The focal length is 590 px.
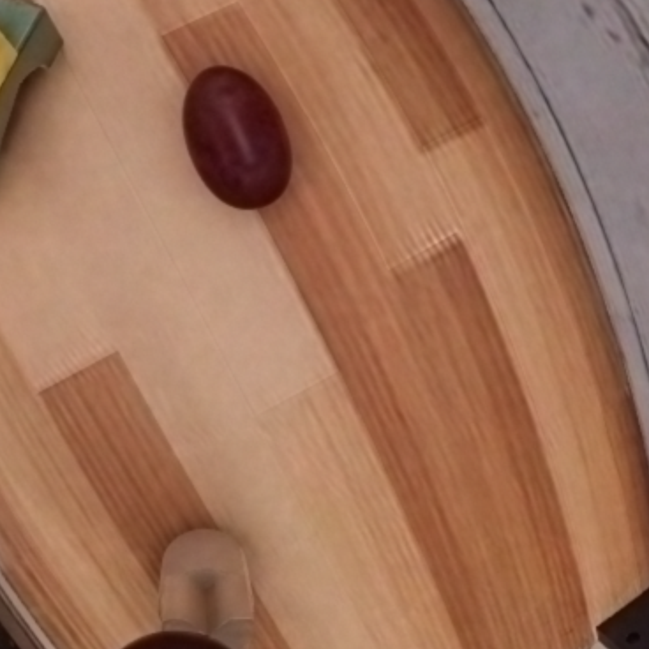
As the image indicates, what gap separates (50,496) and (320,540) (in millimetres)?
94

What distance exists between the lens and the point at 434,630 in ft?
0.69

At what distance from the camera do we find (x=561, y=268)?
20.9cm

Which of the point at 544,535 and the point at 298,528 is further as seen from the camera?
the point at 544,535

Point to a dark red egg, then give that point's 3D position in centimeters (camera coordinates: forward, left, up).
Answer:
(223, 150), at (16.4, 2.9, 5.1)

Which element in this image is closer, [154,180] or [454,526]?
[154,180]

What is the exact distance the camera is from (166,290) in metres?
0.18

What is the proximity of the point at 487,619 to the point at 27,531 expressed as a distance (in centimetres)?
18.3

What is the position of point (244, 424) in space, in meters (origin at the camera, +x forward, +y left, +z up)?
(0.186, 0.026, -0.032)

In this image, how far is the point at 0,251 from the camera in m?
0.16

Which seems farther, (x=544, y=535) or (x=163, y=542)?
(x=544, y=535)

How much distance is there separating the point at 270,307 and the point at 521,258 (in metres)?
0.09

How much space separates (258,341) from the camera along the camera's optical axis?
0.608ft

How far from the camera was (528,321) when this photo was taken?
0.678 feet

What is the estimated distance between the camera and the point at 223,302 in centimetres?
18.2

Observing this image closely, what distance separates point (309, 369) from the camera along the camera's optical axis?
0.622 ft

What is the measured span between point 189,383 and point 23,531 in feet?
0.26

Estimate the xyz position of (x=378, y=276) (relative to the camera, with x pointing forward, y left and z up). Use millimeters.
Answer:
(192, -18, 16)
